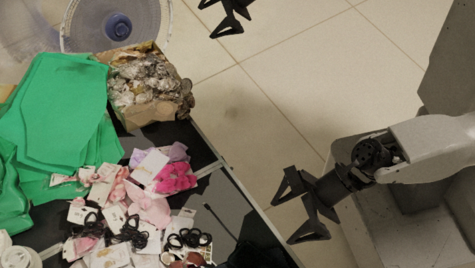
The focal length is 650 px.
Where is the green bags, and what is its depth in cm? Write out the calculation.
Position in the image: (66, 95)
Edges: (20, 105), (101, 119)
Size in the image = sqrt((101 - 20)^2 + (119 - 105)^2) = 82 px
Physical size ≈ 21.0 cm
Distance = focal length * physical size / size in the image = 650 * 21.0 / 82 = 166.5 cm
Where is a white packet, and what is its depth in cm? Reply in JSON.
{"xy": [153, 247], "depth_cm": 139.3}
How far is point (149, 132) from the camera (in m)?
1.603
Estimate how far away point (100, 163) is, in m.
1.542
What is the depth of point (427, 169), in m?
1.143
